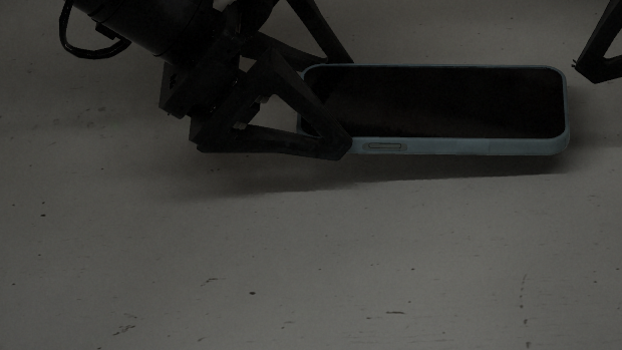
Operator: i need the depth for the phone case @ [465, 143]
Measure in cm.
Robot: 156 cm
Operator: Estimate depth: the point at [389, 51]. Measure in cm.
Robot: 170 cm
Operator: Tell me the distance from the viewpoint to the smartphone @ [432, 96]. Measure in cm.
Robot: 160 cm
